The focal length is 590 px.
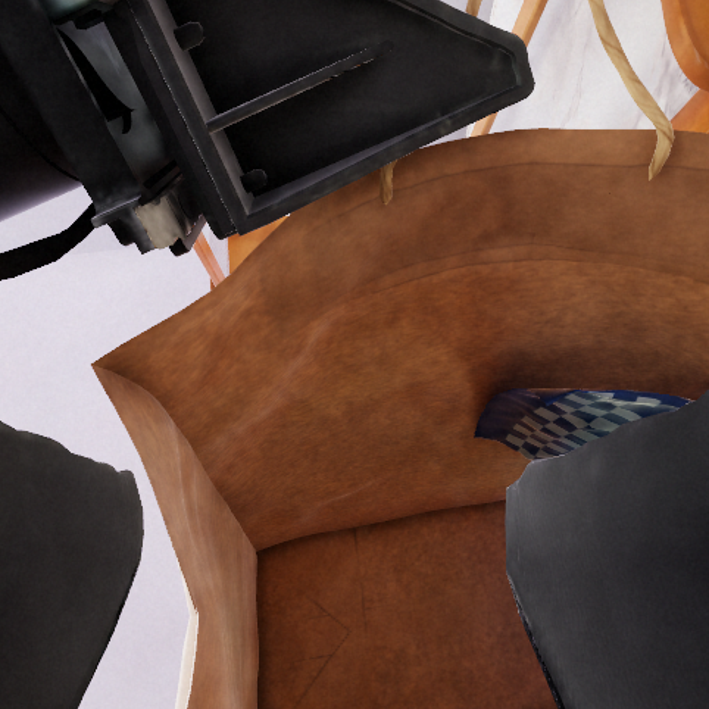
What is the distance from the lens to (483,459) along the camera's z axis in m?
0.341

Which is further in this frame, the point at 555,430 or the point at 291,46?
the point at 555,430

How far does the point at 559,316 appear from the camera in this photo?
0.743 ft

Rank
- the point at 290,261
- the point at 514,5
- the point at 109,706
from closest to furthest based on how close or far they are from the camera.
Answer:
the point at 290,261, the point at 514,5, the point at 109,706

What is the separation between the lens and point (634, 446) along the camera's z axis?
1.69 inches

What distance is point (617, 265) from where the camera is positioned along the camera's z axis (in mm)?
196

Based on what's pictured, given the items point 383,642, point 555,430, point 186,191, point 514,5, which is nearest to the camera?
point 186,191

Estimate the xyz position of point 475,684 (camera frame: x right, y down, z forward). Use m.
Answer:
(0.074, 0.201, 0.361)

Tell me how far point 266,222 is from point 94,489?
8.5cm

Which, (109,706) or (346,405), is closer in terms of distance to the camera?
(346,405)

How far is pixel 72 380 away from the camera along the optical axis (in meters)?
0.728

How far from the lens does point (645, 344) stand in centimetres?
23.7

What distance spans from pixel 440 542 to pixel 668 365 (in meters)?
0.207

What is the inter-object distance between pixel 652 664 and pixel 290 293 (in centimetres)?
14.0

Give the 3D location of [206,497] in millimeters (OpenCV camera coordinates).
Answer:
(-58, 57, 232)

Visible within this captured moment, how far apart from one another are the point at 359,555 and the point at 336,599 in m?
0.031

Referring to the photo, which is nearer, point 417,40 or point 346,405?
point 417,40

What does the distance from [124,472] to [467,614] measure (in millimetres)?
357

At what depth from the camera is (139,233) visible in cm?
11.7

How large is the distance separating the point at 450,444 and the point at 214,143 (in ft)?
0.766

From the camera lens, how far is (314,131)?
0.144 meters

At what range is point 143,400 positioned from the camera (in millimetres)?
144

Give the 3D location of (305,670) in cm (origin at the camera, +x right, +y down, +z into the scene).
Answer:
(-3.0, 19.4, 36.4)
